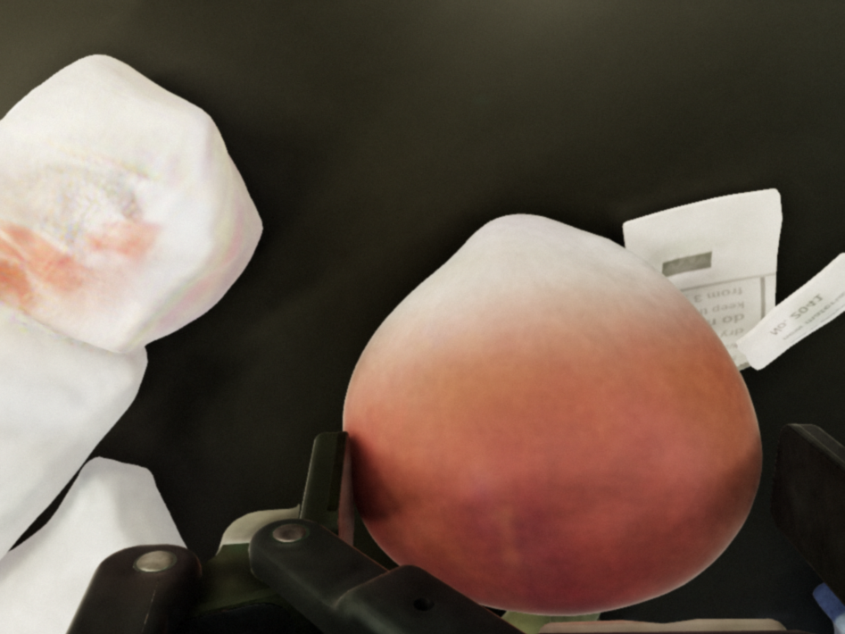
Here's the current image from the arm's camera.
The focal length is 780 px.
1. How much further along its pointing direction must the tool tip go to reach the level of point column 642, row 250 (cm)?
It's 1.8 centimeters.
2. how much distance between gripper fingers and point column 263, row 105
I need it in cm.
The fingertips are 9.6 centimeters from point column 263, row 105.
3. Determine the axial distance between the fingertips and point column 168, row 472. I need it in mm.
Around 37 millimeters to go.
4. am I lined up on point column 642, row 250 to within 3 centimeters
Nope
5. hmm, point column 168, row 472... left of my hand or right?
I'd say left.
